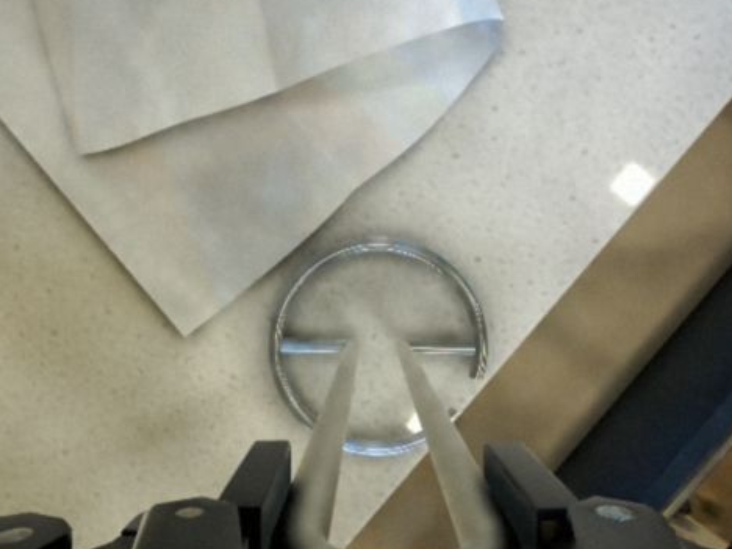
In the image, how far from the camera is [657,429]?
0.488m

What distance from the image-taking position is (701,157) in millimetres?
582

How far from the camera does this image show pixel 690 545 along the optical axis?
0.246 feet

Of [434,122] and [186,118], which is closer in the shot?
[186,118]

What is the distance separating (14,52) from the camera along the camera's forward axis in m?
0.397

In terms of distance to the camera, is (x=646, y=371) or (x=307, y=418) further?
(x=646, y=371)

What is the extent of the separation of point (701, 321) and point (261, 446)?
0.555 metres

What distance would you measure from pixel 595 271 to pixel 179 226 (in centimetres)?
38.9

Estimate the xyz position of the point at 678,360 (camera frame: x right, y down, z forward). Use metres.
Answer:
(0.283, 0.078, 0.539)

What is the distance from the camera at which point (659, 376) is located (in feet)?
1.790

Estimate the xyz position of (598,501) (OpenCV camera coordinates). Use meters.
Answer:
(0.030, 0.029, 0.075)

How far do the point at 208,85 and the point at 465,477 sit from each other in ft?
1.038

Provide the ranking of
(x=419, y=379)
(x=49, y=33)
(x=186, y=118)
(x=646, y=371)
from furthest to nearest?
(x=646, y=371), (x=49, y=33), (x=186, y=118), (x=419, y=379)

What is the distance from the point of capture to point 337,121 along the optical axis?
387 millimetres

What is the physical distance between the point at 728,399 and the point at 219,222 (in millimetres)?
394

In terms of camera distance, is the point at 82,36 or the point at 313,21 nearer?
the point at 313,21

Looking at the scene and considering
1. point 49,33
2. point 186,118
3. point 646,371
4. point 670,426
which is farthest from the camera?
point 646,371

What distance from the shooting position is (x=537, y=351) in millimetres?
575

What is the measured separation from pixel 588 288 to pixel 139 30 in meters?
0.438

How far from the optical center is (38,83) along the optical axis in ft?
1.302

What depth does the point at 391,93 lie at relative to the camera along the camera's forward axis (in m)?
0.399

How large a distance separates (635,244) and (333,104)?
347 mm

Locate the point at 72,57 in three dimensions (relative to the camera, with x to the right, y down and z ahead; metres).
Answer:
(-0.186, -0.137, 0.389)
